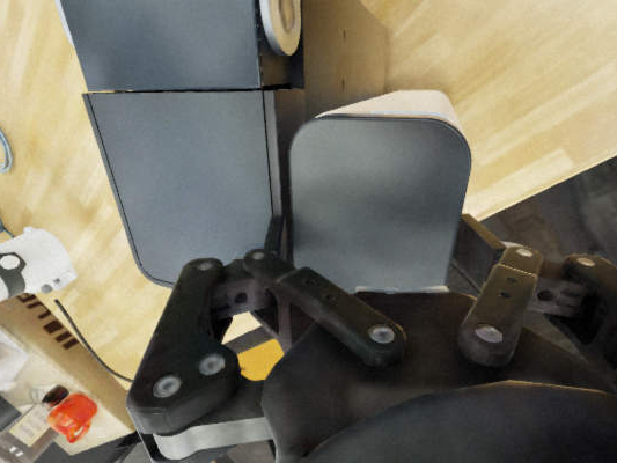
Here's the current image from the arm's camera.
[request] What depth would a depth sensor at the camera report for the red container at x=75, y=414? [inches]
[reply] The camera is 38.6 in from the red container at x=75, y=414.
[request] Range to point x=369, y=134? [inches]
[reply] That's 4.9 in.
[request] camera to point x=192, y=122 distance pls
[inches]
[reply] Its depth is about 6.0 in.
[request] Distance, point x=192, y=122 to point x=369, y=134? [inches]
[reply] Somewhere around 3.5 in.
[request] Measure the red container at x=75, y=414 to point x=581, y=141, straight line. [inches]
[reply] Straight line: 55.3 in.
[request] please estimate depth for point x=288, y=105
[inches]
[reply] 5.7 in, roughly.
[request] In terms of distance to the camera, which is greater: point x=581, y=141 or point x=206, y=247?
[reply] That would be point x=581, y=141.
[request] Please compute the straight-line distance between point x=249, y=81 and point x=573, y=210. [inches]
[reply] Best guess: 49.0 in.
